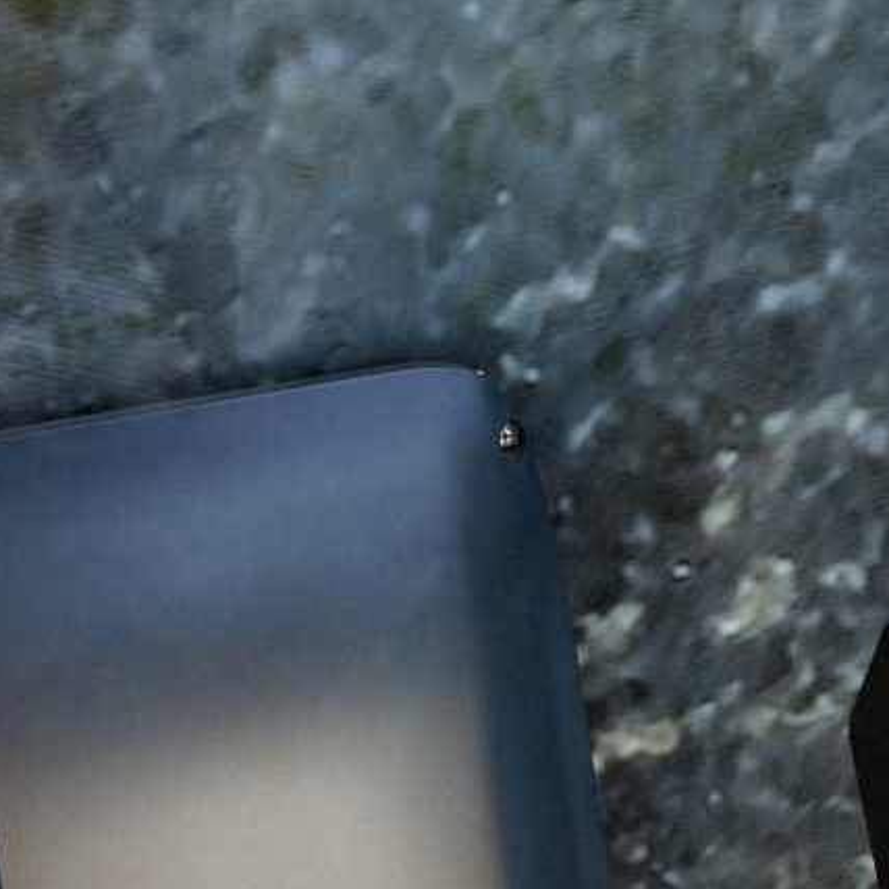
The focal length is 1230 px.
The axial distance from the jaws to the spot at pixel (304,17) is fourteen centimetres.
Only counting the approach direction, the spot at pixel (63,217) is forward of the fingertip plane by twelve centimetres.
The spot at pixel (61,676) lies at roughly eighteen centimetres from the camera.
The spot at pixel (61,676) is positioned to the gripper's left.
